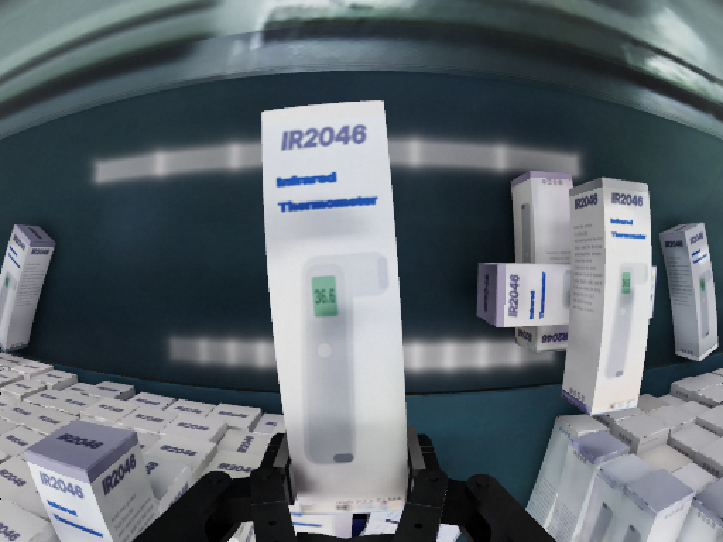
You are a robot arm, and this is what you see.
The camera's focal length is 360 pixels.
1. Next: the white box located at (322, 297) or the carton located at (572, 496), which is closer to the camera?
[A] the white box
[B] the carton
[A] the white box
2. Estimate how far the carton located at (572, 496) lies from the white box located at (322, 297) in the physical scene.
[A] 7.2 inches
[B] 13.6 inches
[B] 13.6 inches
3. What is the true 3D distance from the point at (213, 332) to the point at (662, 196)?
[A] 11.7 inches
[B] 82.8 inches
[C] 43.2 inches
[D] 22.5 inches
[D] 22.5 inches
4. i need the depth for the point at (672, 391)
[A] 13.3 inches
[B] 7.3 inches
[A] 13.3 inches
5. Camera-to-point at (662, 196) range?
[A] 13.6 inches
[B] 27.8 inches
[A] 13.6 inches
6. Find the depth of the point at (182, 83).
[A] 6.2 inches
[B] 13.4 inches
[B] 13.4 inches
7. Compute the depth of the point at (213, 332) in camera coordinates.
[A] 13.8 inches
[B] 25.3 inches
[A] 13.8 inches
